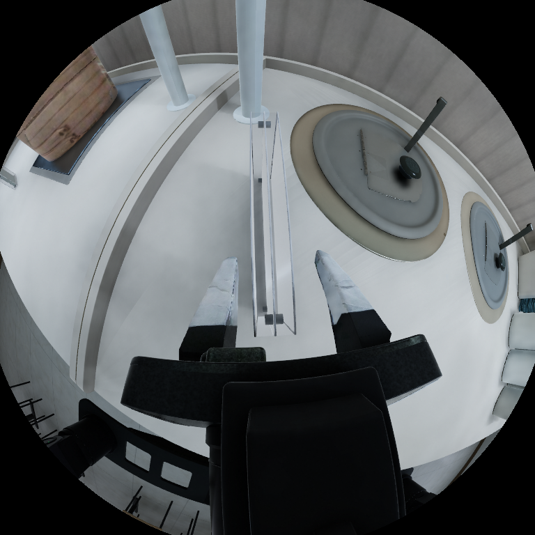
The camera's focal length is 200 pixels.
[request] Which way is the steel ladle handle at (x=415, y=137) from the fingertips, left or right, and how far? Report lengths in inches. Round it.
[reply] right: 10 inches
[request] Camera view: the point at (x=127, y=297) left or right of the gripper?
[reply] left
[request] Is the gripper lined up with the sign at (x=263, y=180) to within 1 inch? (yes/no)
[reply] no
[request] Gripper needs to go left or right to reach the grey lid at (x=343, y=140)?
[reply] right
[request] how far in front of the tool tip is the steel ladle handle at (x=415, y=137), along the approach
Report lengths in inches. Round it.
[reply] approx. 8 inches
[request] how far in front of the tool tip is the grey lid at (x=343, y=140), along the approach
Report lengths in inches. Round it.
[reply] approx. 8 inches
[request] Robot, is the point at (x=432, y=175) under 30 inches from your finger tips? (yes/no)
[reply] yes
[request] Is the gap between the fingertips and the point at (x=148, y=171) smaller than 6 inches? (yes/no)
[reply] no
